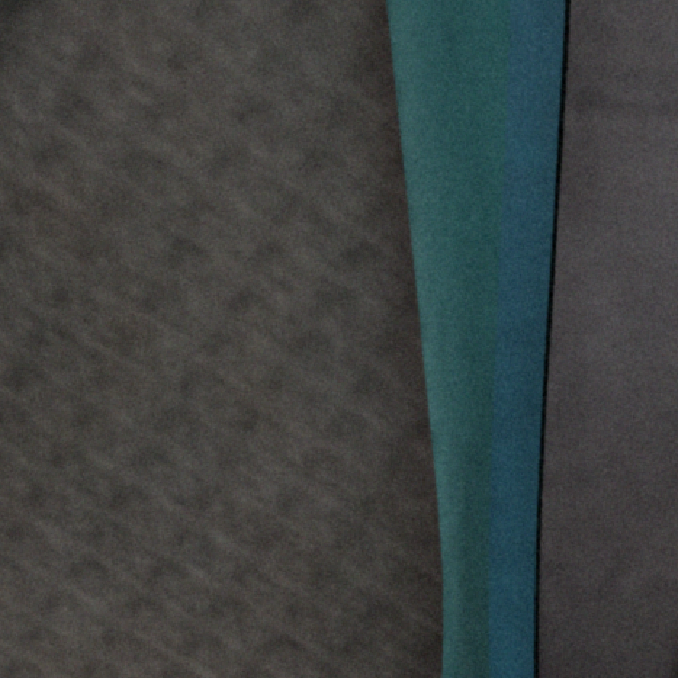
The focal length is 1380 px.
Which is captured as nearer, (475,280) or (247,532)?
(475,280)

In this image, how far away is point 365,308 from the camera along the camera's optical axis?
204mm

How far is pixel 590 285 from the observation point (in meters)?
0.195

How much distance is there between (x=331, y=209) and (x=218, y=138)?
0.73 inches

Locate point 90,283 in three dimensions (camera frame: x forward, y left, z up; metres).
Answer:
(0.204, 0.036, 0.008)

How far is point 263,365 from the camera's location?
20.8cm

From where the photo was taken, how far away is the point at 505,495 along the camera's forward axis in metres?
0.100

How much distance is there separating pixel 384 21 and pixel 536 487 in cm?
10.5

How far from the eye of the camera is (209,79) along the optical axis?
0.194m

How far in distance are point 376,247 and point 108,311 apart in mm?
41

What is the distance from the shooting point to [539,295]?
9.5 centimetres

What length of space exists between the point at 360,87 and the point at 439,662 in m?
0.094

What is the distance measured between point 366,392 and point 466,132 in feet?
0.333

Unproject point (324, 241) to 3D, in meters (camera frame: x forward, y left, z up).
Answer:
(0.201, 0.002, 0.014)

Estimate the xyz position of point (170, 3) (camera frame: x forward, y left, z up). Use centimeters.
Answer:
(19.1, 2.2, 4.5)

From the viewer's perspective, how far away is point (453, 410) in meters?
0.131

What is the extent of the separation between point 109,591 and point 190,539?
1.7cm

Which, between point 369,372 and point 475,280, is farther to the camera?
point 369,372

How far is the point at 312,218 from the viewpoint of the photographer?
200 mm

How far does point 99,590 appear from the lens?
221 mm
